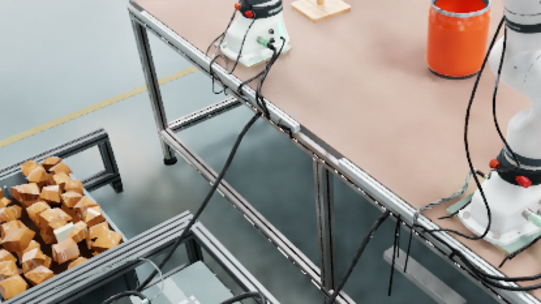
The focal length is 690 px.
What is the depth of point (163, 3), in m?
2.518
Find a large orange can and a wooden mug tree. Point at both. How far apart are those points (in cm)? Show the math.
Large orange can: pixel (453, 58), depth ~ 196.5 cm
Wooden mug tree: pixel (321, 9), depth ~ 237.7 cm
Gap across the image ~ 45.2 cm
Depth gap = 237.7 - 196.5 = 41.2 cm
Distance = sqrt(gap across the image**2 + depth gap**2) = sqrt(45.2**2 + 41.2**2) = 61.2 cm
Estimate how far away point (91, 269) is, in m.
2.125
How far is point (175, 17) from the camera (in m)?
2.424
